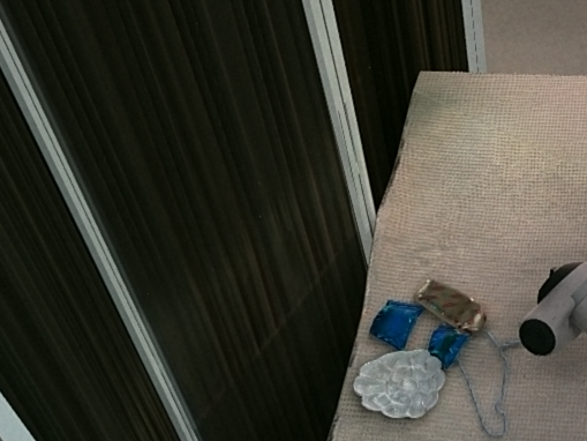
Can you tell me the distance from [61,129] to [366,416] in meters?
0.82

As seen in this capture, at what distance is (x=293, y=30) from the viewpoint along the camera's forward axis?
2027mm

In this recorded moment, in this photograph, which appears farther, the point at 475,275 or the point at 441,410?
the point at 475,275

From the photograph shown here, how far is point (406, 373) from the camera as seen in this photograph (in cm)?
210.6

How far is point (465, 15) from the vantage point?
10.067ft

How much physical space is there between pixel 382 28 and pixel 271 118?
96.9cm

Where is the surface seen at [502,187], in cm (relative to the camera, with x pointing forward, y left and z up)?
(243.8, -48.9, 7.7)

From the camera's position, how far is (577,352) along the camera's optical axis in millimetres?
2061

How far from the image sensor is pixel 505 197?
7.911 ft

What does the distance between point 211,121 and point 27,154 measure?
17.86 inches

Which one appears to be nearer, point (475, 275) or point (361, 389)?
point (361, 389)

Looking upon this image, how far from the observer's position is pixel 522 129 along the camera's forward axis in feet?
8.43

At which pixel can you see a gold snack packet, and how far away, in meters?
[465, 316], 2.136 meters

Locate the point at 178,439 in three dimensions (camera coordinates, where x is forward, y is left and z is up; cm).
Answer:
(222.1, 24.2, -46.0)

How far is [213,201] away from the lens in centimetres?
204.7

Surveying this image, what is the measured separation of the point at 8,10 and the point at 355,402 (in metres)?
1.01

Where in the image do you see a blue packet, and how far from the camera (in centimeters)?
(396, 314), 219.6 centimeters

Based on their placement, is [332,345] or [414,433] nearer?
[414,433]

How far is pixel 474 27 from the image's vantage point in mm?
3105

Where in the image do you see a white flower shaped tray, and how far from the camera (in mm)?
(413, 372), 2102 mm
